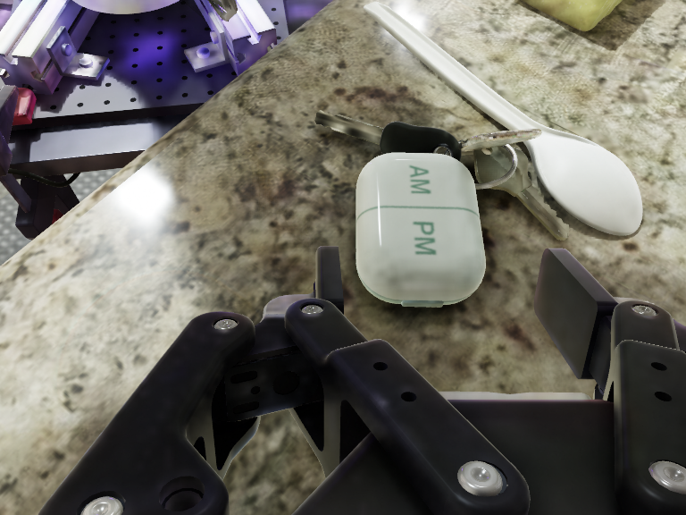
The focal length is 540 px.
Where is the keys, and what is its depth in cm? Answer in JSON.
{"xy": [514, 174], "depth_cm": 21.7}
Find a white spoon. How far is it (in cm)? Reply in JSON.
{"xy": [617, 210], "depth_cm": 20.6}
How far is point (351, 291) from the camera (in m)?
0.194
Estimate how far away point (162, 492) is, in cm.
7.4
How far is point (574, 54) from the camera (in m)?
0.264
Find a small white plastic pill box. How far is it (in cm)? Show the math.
Pixel: (405, 197)
Opposite edges: (355, 230), (481, 230)
Size in the image = 481 - 355 = 126 px
Real size ~ 4.3 cm
Distance from the camera = focal length * real size / size in the image = 540 * 4.3 / 126 = 18.4 cm
